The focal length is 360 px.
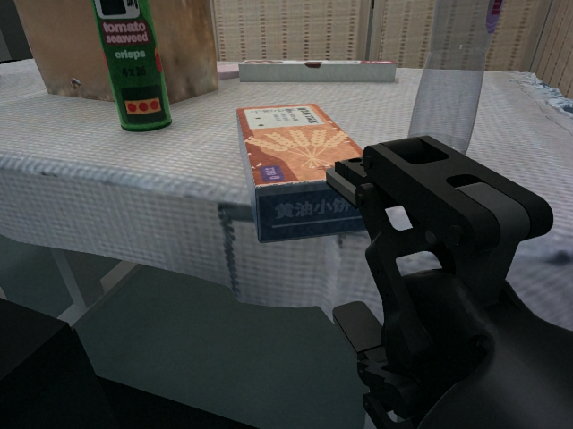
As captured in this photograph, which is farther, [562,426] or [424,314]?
[424,314]

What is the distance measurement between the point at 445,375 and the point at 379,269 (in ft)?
0.13

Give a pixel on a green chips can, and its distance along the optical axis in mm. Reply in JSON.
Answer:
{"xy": [138, 50], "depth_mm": 426}

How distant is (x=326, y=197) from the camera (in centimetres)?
24.6

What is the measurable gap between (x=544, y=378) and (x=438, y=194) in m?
0.05

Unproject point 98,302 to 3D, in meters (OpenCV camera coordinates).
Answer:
(-0.615, 0.289, 1.182)

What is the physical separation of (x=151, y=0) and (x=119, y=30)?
15.9 cm

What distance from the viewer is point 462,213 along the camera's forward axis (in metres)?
0.09

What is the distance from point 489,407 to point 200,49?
2.197ft

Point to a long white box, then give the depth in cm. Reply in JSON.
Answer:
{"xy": [257, 72], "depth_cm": 74.4}

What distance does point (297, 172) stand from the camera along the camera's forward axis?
0.25m

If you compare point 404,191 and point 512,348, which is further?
point 404,191

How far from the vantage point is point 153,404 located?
749mm

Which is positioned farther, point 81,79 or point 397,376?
point 81,79

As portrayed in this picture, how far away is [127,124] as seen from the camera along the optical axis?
0.47m

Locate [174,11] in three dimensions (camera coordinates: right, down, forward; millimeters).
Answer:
(-177, -321, 569)

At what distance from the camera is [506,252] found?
0.10m

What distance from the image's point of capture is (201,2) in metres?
0.61

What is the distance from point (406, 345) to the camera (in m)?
0.12
